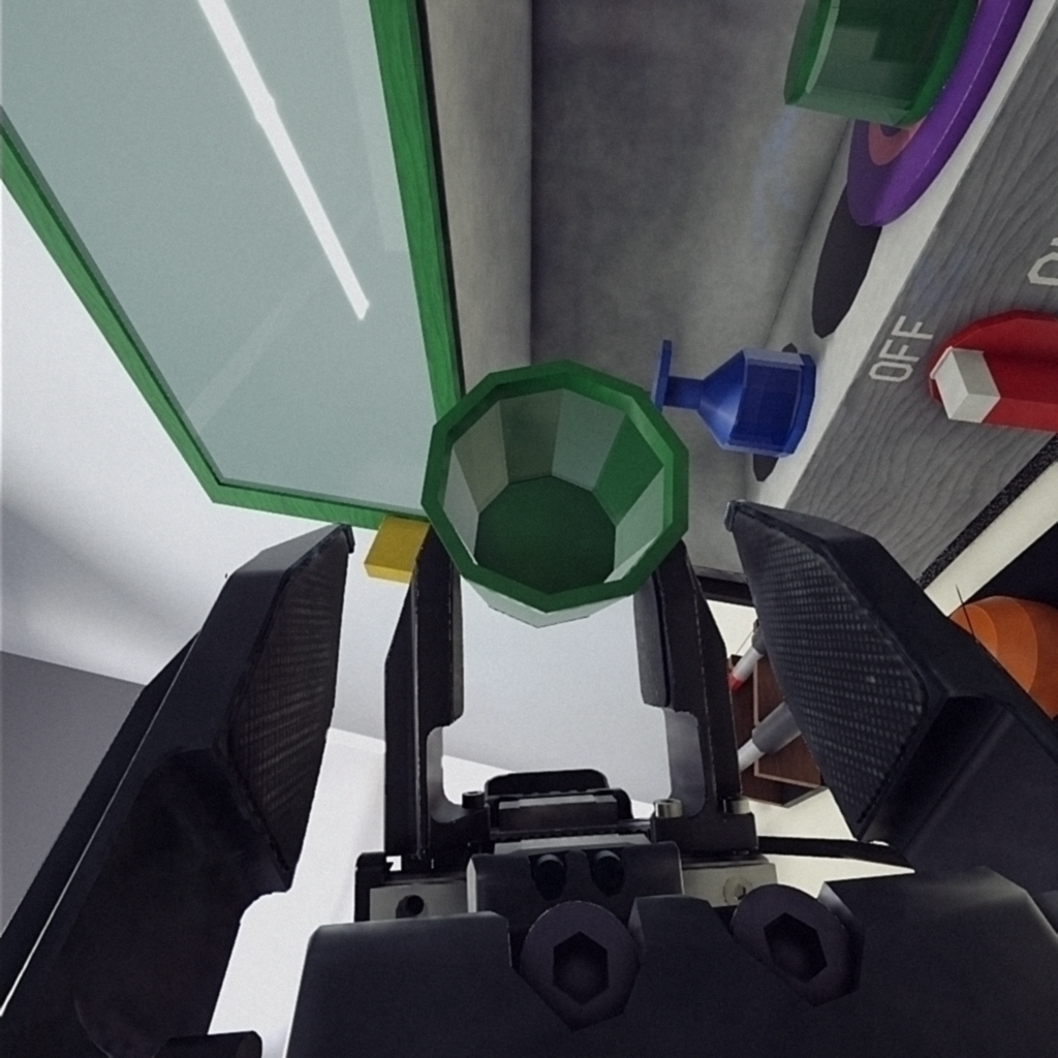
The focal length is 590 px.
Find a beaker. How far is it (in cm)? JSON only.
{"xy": [538, 517], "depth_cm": 14.7}
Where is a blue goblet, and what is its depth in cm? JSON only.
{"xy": [749, 397], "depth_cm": 24.8}
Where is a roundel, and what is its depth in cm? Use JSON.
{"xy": [880, 175], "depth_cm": 19.7}
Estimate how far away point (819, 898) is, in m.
0.031
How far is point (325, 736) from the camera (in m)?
0.085
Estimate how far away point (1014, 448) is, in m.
0.214
